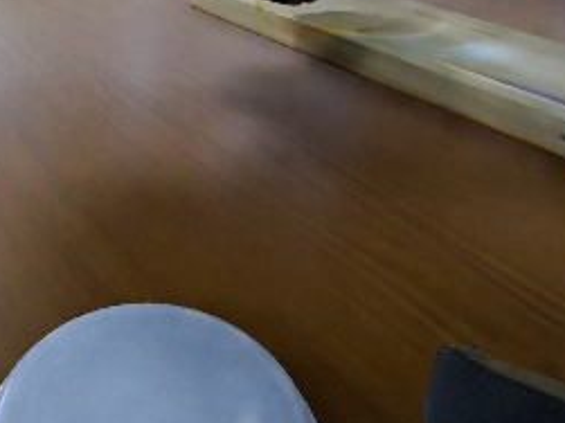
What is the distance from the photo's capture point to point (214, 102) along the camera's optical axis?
265mm

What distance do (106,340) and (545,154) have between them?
21.1 cm

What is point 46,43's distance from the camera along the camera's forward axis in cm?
29.8

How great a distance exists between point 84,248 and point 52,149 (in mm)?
67

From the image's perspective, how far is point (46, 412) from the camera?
3.85 inches

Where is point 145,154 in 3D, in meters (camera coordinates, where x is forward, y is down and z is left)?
(0.218, -0.024, 0.060)

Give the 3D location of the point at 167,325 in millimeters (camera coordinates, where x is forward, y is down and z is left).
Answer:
(124, 28, 29)

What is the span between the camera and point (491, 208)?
22.5cm

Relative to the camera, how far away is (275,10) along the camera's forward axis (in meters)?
0.333

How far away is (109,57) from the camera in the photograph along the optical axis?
0.293 metres

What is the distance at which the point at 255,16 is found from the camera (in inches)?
13.35

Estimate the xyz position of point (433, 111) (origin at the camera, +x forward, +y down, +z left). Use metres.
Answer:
(0.286, -0.045, -0.063)

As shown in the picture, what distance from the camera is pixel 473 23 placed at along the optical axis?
1.129 ft

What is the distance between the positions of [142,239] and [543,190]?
0.512ft

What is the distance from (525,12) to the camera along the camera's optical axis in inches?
16.92
